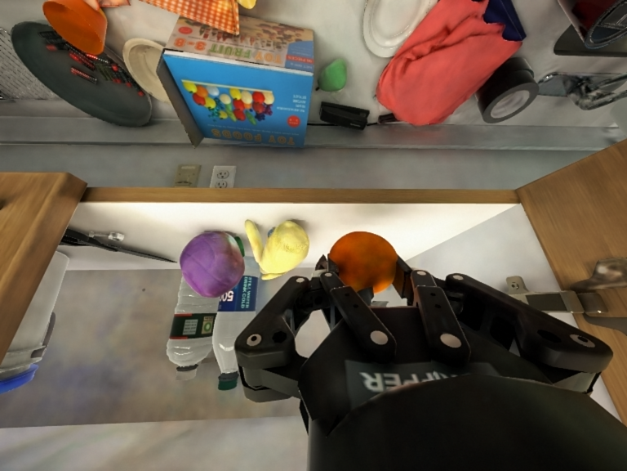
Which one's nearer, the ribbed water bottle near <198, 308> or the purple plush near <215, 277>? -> purple plush
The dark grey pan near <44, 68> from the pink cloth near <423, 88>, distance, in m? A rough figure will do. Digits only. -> 1.01
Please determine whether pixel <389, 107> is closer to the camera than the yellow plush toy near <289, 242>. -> no
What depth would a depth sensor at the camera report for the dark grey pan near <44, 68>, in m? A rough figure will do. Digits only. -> 0.51
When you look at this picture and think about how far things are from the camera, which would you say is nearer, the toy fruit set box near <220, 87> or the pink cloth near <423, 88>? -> toy fruit set box
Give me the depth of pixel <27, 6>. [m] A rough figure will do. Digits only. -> 0.41
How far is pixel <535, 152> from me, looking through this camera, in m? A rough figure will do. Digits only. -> 0.68
